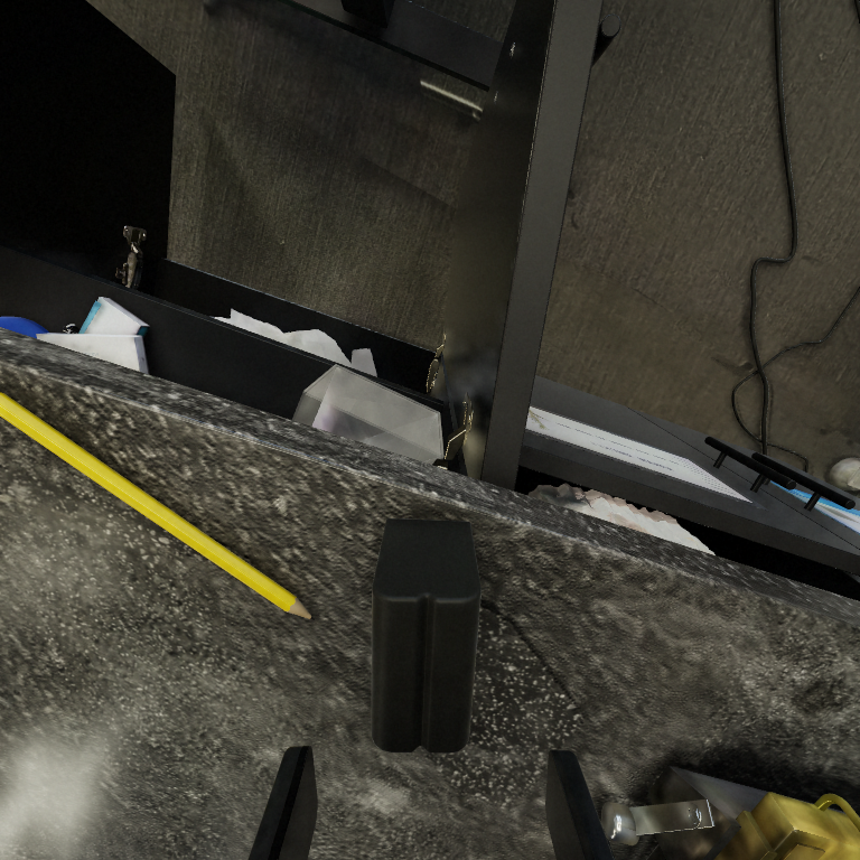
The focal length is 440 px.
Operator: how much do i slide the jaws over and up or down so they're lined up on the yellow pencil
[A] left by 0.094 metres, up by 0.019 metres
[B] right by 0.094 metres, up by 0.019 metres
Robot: [A] left by 0.094 metres, up by 0.019 metres
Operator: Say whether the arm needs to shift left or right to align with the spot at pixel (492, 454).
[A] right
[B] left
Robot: [A] right
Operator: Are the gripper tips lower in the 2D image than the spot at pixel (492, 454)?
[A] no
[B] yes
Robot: [B] yes
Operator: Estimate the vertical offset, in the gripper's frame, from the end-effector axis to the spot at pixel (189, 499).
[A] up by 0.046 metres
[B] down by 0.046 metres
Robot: [A] up by 0.046 metres
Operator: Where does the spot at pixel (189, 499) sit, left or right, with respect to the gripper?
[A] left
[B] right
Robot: [A] left
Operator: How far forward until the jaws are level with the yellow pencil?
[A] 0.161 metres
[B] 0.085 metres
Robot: [B] 0.085 metres
